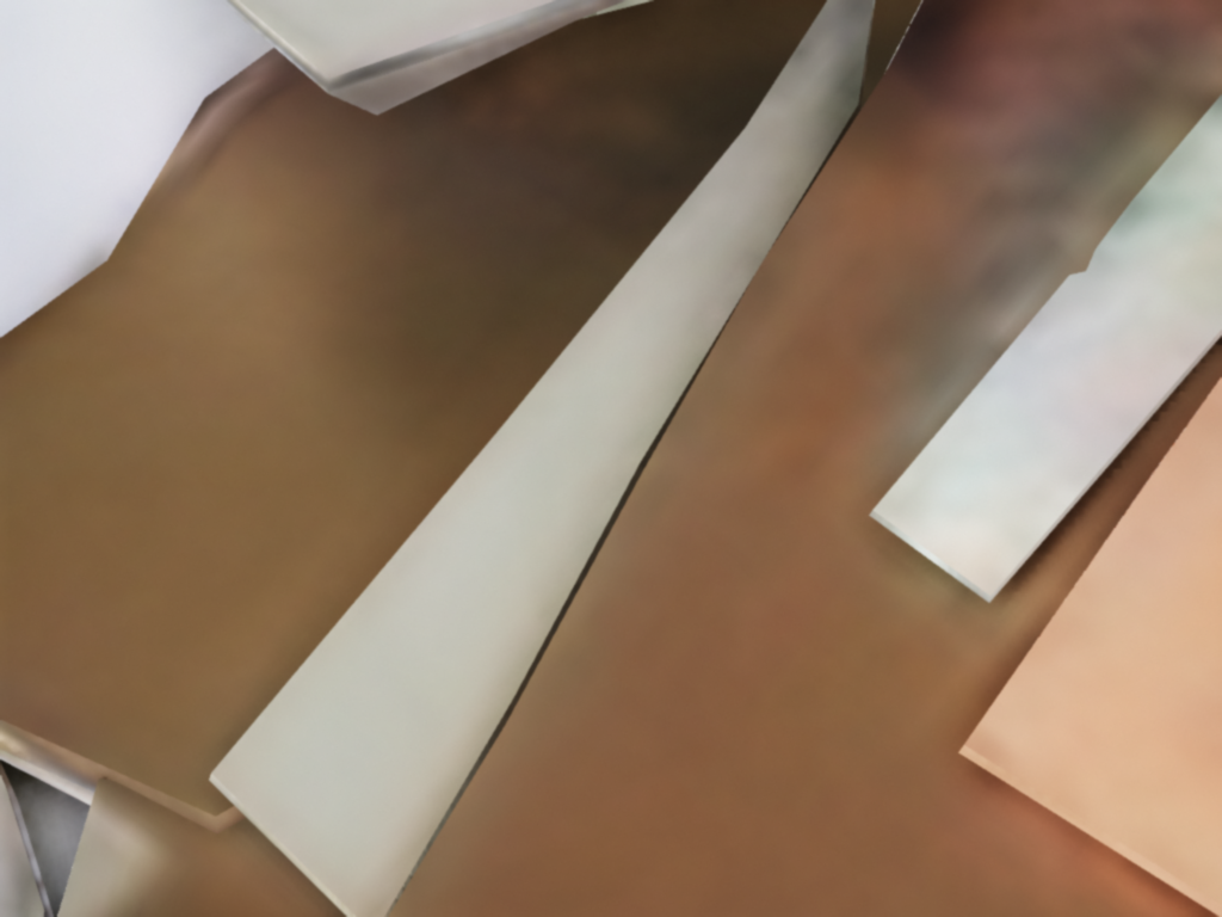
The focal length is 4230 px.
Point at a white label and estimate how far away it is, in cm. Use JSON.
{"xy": [1012, 486], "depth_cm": 73.8}
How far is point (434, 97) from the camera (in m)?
0.868
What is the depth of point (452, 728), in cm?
75.2
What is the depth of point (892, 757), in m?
0.733
